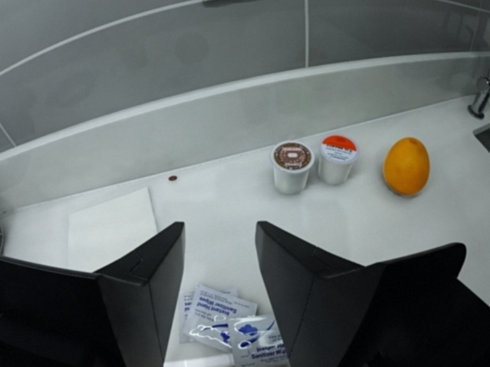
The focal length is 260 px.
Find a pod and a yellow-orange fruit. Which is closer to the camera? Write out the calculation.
Pod: pixel (288, 153), depth ~ 27.2 cm
Yellow-orange fruit: pixel (401, 177), depth ~ 23.6 cm
Compare the depths: 23.6 < 27.2
Answer: yellow-orange fruit
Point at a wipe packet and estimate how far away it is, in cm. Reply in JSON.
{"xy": [202, 313], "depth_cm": 21.1}
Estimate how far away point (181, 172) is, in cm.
34.7
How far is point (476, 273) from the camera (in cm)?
16.1
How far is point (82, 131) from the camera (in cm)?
28.0
